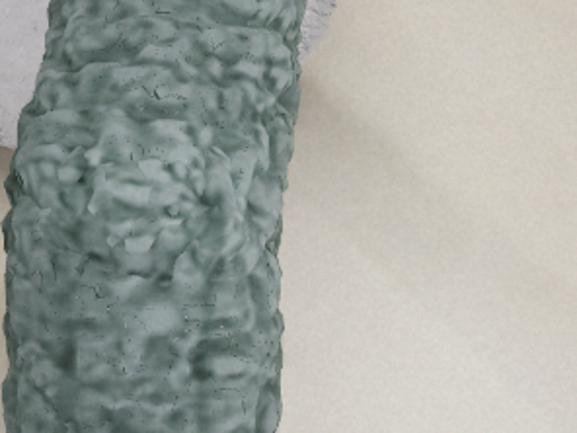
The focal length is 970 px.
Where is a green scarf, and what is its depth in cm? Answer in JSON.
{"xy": [143, 174], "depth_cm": 10.1}
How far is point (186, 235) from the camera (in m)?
0.101
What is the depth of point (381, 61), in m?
0.271
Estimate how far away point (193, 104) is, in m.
0.105
